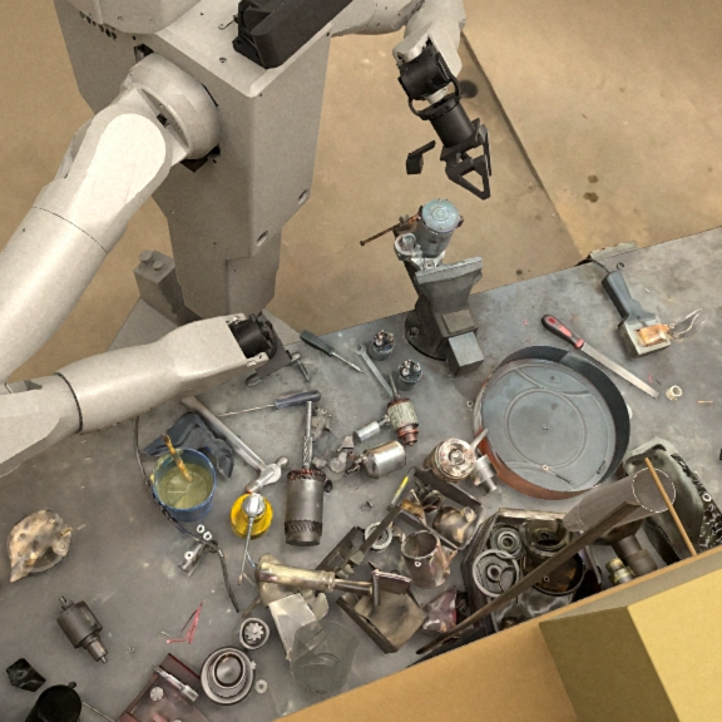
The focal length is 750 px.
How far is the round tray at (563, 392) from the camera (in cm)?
154.3
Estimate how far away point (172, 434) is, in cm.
148.1
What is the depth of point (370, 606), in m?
1.32
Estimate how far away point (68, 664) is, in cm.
130.7
